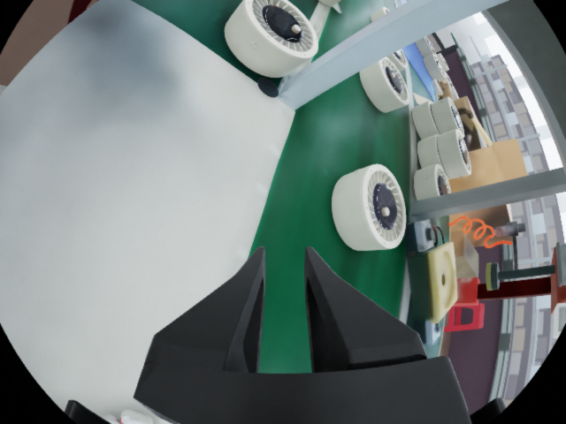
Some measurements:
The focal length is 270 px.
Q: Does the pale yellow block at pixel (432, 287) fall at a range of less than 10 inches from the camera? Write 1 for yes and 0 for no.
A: 0
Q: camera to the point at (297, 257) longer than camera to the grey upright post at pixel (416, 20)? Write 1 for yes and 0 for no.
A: 1
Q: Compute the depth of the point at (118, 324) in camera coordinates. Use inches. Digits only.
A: 8.2
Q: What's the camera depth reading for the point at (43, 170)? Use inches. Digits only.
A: 7.2
